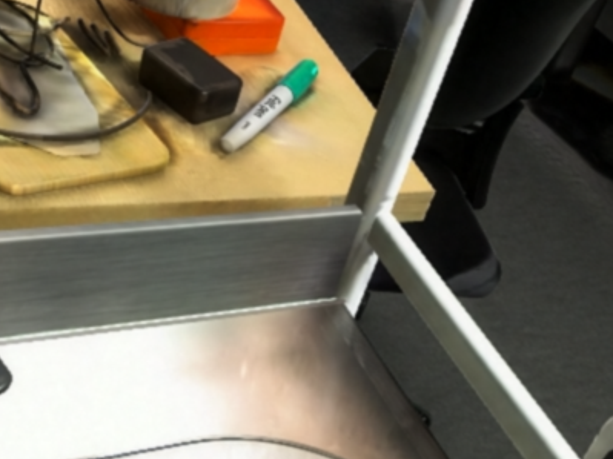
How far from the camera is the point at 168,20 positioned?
2.630ft

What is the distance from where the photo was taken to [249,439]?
1.733 ft

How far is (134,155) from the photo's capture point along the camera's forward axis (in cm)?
66.7

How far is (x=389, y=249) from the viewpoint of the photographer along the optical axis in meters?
0.595

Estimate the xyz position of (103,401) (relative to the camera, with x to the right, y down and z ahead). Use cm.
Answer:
(-10.0, 8.5, 52.7)

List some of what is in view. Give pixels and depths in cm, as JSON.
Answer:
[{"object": "black power adapter", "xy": [178, 89], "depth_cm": 72.3}, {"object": "black cable", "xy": [29, 62], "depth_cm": 70.5}]

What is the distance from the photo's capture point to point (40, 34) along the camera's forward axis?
0.738 metres

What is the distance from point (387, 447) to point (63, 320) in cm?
18.0

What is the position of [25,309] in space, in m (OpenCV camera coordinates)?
(-0.140, 0.040, 0.536)

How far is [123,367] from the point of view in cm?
54.8

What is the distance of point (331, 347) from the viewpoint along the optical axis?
1.977 ft

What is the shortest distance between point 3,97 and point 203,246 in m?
0.196

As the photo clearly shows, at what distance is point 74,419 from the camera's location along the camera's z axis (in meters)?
0.512
